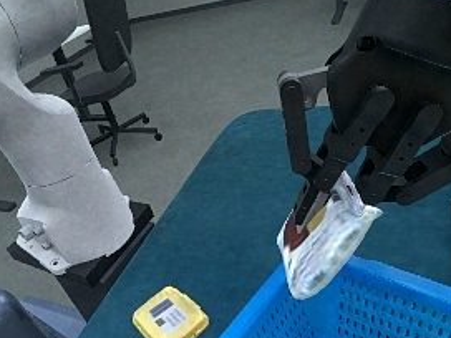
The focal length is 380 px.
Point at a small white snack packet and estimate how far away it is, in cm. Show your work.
Pixel: (304, 269)
Endpoints: (285, 271), (359, 197)
Apparent size = √((359 − 285)² + (271 − 197)²) = 105 px
Actual size ≈ 7.1 cm
Distance = focal length × actual size ÷ apparent size = 380 × 7.1 ÷ 105 = 25.7 cm
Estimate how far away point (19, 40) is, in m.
0.426
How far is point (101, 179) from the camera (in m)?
0.563
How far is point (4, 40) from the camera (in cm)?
41.0
